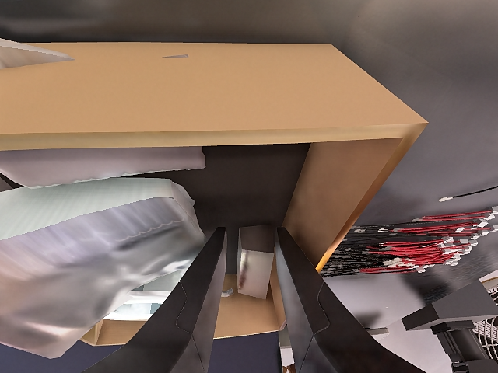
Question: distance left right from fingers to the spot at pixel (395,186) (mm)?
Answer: 86 millimeters to the right

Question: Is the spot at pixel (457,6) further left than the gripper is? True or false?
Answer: False

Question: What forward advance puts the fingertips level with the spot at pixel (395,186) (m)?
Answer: 0.033 meters

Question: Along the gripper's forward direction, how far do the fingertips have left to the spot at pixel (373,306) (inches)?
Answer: 4.1 inches

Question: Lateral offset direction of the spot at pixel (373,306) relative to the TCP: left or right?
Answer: Right

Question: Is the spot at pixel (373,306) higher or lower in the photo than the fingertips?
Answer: Lower

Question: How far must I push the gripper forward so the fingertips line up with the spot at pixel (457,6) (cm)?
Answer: 1.2 centimeters

